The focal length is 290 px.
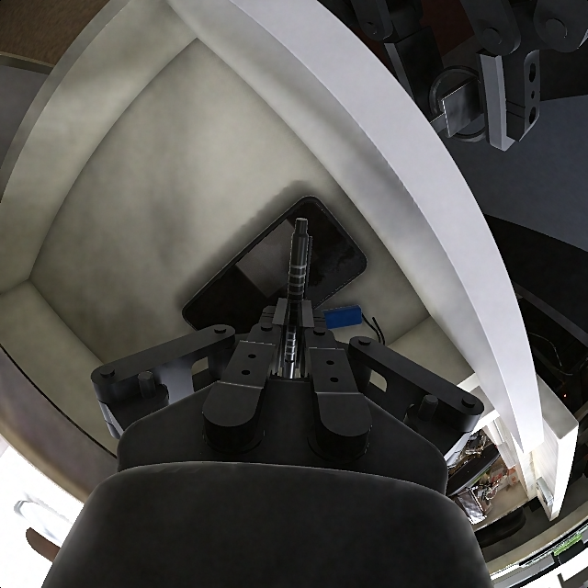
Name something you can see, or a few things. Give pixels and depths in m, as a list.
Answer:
- blue usb stick (351,317): 0.241 m

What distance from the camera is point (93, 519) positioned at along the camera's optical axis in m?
0.021

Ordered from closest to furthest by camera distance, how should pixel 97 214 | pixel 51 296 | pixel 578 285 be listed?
pixel 97 214, pixel 51 296, pixel 578 285

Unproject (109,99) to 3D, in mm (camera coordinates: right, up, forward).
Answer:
(-141, 148, 151)

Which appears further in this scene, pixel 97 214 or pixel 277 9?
pixel 97 214

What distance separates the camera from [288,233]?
21.3 centimetres

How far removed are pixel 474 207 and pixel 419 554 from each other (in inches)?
3.11

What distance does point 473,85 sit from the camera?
0.065m

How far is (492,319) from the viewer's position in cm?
8.0

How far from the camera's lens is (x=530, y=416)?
4.05 inches

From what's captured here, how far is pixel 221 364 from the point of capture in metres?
0.109

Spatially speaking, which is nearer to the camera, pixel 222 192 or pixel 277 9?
pixel 277 9

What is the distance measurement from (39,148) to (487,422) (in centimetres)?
41.5

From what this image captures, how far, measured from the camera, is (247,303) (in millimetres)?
237

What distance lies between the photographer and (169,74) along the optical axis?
169 millimetres

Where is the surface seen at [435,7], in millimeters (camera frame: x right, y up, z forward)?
(201, 409, 224)

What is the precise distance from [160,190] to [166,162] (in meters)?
0.024

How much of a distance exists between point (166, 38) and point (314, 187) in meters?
0.168
